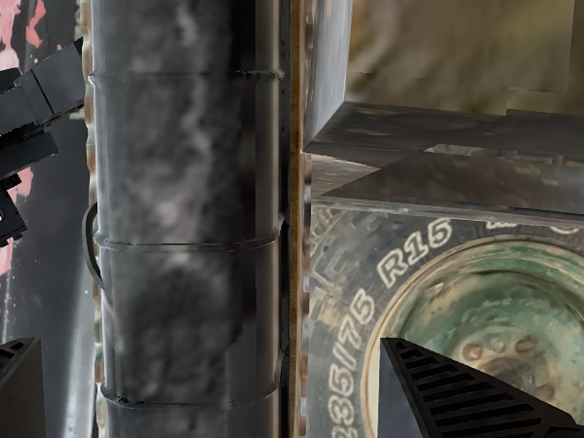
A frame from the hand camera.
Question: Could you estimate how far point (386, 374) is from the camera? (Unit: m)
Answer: 0.165 m

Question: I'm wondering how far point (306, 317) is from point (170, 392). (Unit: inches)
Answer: 1.8 in

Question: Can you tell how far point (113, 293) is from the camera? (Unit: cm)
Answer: 15.9 cm

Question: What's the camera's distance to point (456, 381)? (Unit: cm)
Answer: 15.4 cm

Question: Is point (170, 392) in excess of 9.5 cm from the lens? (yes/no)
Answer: yes

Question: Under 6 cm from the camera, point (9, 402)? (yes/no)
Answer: no

